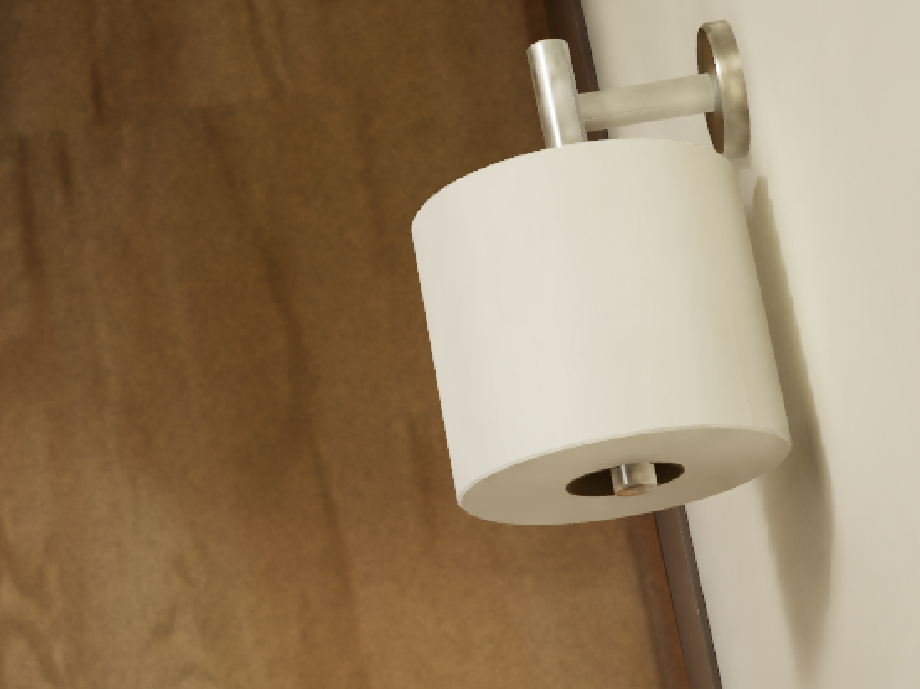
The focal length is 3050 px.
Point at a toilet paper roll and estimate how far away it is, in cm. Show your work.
Pixel: (640, 280)
Endpoints: (434, 363), (762, 297)
Apparent size = √((762 - 434)² + (363 - 297)²) = 335 px
Physical size ≈ 11.5 cm
Distance = focal length × physical size / apparent size = 3050 × 11.5 / 335 = 104.7 cm
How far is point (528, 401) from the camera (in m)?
1.016
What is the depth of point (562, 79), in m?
1.080
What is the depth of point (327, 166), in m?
1.594
